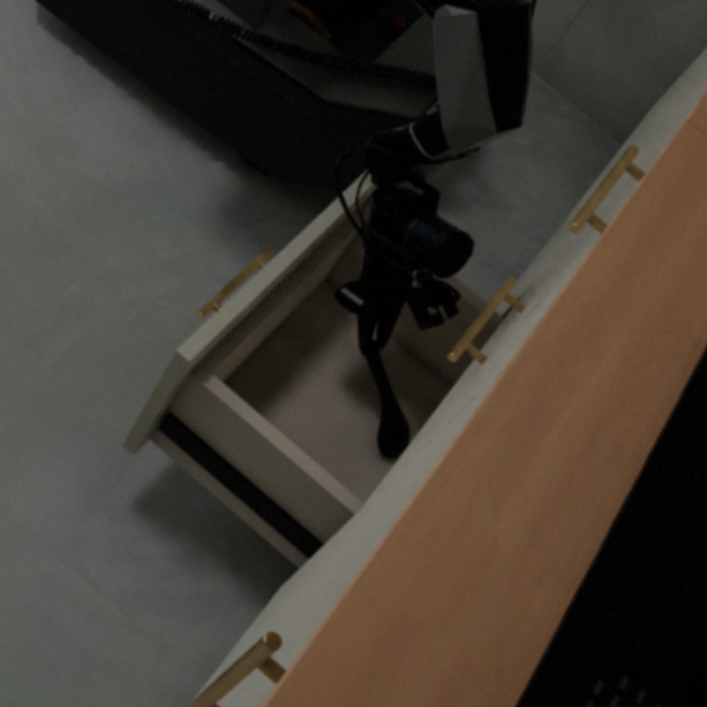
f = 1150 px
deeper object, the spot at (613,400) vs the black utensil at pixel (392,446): the black utensil at pixel (392,446)
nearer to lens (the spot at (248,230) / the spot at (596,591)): the spot at (596,591)
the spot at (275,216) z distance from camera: 174.5 centimeters
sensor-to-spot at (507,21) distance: 109.1 centimeters
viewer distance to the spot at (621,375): 71.6 centimeters
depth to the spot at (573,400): 68.8 centimeters
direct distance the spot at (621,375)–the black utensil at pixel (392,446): 70.3 centimeters
